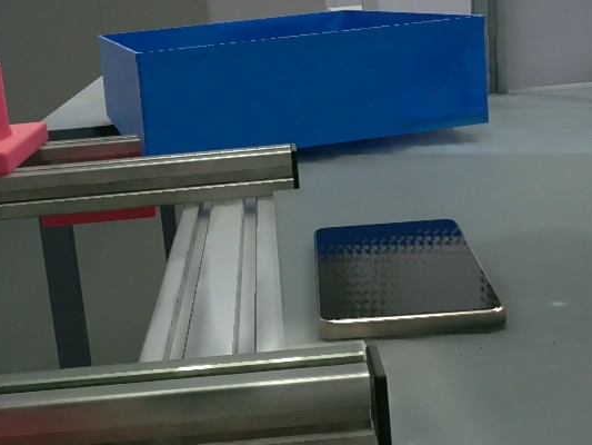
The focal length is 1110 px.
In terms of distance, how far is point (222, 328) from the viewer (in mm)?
490

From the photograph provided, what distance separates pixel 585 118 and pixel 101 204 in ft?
1.39

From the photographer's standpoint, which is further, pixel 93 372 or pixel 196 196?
pixel 196 196

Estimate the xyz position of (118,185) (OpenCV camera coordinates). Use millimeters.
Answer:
(-120, -25, 751)

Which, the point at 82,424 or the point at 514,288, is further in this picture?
the point at 514,288

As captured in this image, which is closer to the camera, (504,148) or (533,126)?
(504,148)

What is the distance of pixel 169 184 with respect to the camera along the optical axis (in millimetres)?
752

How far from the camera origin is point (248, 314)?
53.6 centimetres

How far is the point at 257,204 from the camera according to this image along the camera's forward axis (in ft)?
2.40

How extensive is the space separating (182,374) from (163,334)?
0.441 ft

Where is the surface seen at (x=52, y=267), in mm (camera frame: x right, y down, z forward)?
(-262, 48, 1197)

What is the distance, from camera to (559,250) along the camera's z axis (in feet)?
1.80

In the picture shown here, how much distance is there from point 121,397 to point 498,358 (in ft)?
0.49

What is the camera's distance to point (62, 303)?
3.959ft

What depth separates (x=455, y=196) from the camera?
2.247 feet

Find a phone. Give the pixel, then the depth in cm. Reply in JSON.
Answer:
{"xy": [447, 285], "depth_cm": 47.8}

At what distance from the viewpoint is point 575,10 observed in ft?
3.72

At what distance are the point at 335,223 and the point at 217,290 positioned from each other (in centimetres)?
11.9
